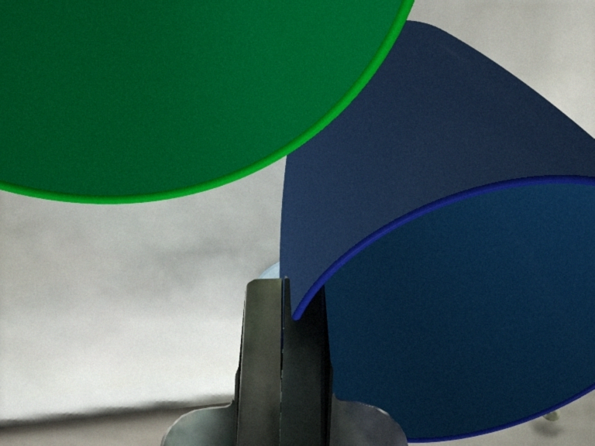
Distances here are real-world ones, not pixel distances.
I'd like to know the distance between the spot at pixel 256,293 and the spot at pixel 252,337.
10 mm.
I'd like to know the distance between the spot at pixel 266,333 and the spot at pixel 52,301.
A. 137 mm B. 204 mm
A
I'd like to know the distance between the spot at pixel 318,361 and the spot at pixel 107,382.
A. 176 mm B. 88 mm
A
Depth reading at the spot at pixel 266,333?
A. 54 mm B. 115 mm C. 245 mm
B
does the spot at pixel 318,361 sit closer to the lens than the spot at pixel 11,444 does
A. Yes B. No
A
